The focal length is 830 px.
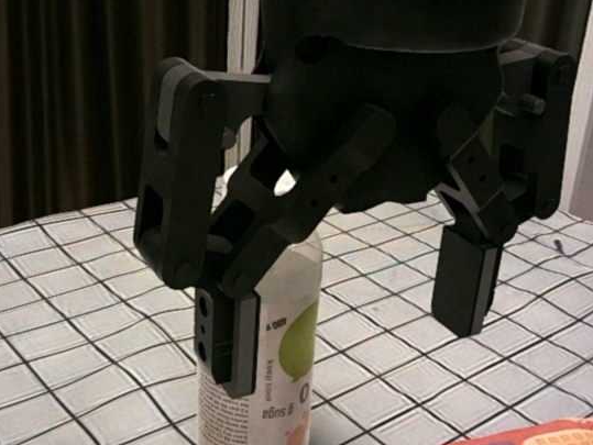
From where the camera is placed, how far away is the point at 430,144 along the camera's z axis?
255 mm

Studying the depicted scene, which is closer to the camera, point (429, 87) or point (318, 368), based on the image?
point (429, 87)

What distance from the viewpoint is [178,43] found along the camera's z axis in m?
1.069

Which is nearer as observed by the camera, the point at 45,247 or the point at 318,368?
the point at 318,368

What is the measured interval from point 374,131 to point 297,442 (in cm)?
27.9

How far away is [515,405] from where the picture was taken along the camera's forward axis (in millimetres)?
564

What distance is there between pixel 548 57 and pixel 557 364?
0.395 metres

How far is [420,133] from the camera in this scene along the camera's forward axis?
0.250 metres

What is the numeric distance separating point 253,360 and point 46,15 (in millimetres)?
729

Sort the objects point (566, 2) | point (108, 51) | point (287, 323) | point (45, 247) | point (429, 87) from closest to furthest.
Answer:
1. point (429, 87)
2. point (287, 323)
3. point (45, 247)
4. point (108, 51)
5. point (566, 2)

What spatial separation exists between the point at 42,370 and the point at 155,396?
8.6 centimetres

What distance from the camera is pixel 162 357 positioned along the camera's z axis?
58.7 cm

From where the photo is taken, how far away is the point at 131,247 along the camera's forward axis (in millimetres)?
749

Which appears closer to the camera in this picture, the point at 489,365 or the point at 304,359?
the point at 304,359

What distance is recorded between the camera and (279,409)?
0.447 metres

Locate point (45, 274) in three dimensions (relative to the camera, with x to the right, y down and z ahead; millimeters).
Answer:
(-209, 43, 695)

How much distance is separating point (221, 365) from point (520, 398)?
0.372 meters

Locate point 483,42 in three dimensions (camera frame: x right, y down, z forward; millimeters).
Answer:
(48, -47, 216)

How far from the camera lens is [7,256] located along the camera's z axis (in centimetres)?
71.6

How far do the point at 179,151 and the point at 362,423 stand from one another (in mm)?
364

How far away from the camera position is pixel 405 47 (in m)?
0.211

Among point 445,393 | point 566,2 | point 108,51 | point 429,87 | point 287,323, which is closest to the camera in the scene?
point 429,87

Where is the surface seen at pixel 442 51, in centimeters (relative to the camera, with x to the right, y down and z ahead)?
(3.8, -4.4, 21.4)
